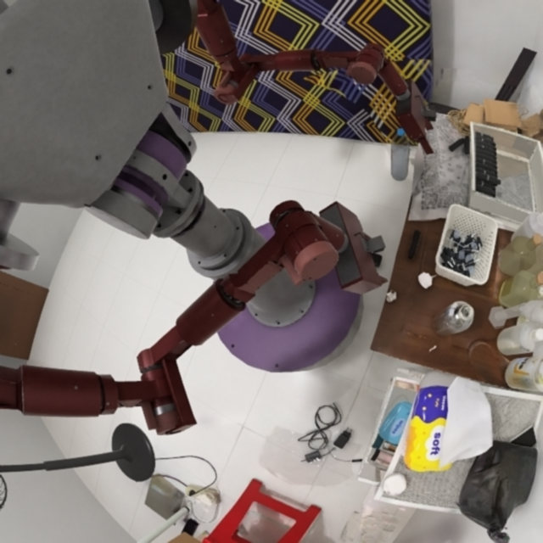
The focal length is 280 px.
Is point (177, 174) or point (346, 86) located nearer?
point (177, 174)

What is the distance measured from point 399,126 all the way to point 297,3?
2.532ft

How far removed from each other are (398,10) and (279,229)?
3.311 feet

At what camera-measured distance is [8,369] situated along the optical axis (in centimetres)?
23.6

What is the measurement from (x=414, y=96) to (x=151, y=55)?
0.612m

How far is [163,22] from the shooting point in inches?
9.09

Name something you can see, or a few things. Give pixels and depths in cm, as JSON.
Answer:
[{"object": "clear plastic bag", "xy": [280, 456], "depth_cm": 99.6}, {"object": "red plastic stool", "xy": [240, 506], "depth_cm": 79.1}, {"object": "white plastic basket", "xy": [483, 234], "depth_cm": 63.0}, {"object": "black bag", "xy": [481, 495], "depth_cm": 29.5}, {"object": "white sheet", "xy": [467, 414], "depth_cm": 36.3}]

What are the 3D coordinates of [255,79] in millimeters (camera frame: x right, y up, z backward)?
(-84, 1032, -1229)

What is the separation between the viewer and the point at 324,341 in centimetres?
83.9

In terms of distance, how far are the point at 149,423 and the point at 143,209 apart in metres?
0.336

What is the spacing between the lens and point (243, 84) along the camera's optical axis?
1.969ft

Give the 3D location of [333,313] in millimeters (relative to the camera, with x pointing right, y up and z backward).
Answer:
(199, -134, -858)

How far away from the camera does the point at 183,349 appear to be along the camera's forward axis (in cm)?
45.4

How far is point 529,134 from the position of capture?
62.1 centimetres

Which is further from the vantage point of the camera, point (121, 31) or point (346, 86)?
point (346, 86)

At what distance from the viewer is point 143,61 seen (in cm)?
20.2

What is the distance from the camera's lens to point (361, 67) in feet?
1.386

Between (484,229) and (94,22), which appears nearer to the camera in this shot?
(94,22)
